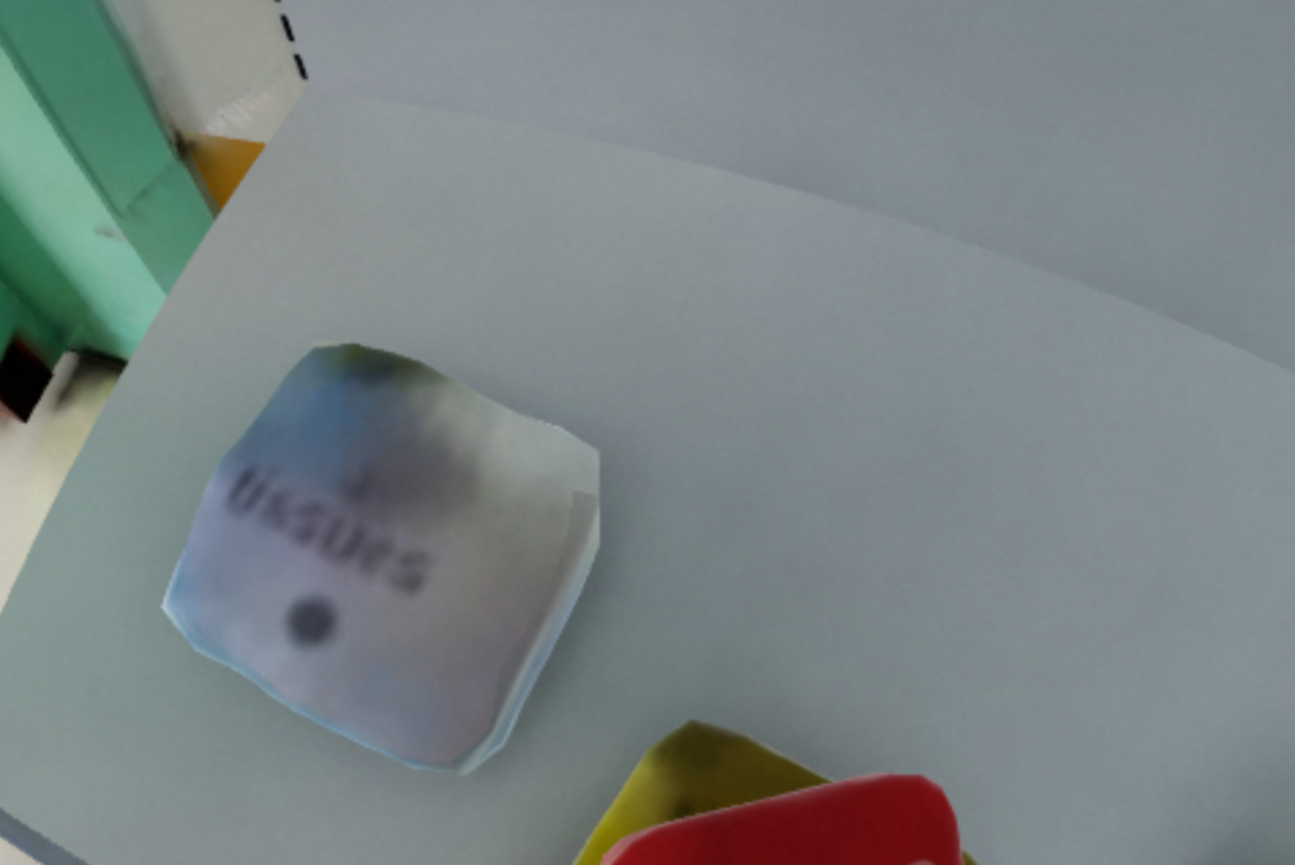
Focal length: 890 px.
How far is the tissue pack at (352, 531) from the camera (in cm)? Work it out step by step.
Actual span ≈ 10.9 cm
Endpoints: (218, 464), (558, 634)
Span in pixels = √((558 - 218)² + (634 - 464)²) = 380 px
Distance from the camera = focal length × actual span / span in pixels = 890 × 10.9 / 380 = 25.5 cm
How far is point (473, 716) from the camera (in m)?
0.217
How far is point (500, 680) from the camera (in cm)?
22.1
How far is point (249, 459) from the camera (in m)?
0.244
